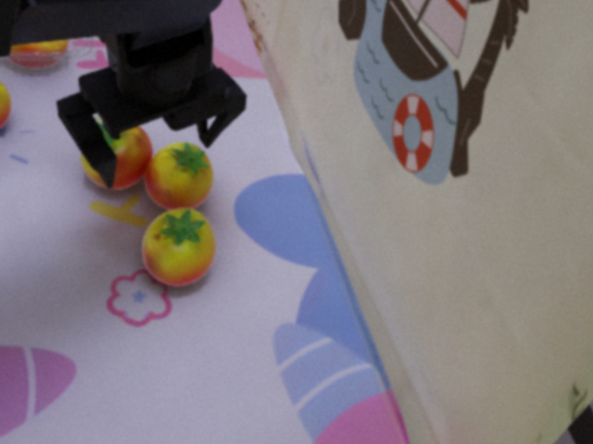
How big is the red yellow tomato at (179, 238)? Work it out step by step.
Real span ≈ 7.2 cm
Edges: (179, 209), (179, 286)
Span in the image = 286 − 209 = 77 px
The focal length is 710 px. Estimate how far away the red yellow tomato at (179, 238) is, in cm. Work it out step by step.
Distance from the camera = focal length × real span / span in the image = 710 × 7.2 / 77 = 66.4 cm
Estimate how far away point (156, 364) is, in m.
0.622
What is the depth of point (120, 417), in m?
0.582
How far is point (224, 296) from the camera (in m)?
0.687
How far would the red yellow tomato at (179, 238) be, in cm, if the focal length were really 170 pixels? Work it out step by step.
Distance from the camera = focal length × real span / span in the image = 170 × 7.2 / 77 = 15.9 cm
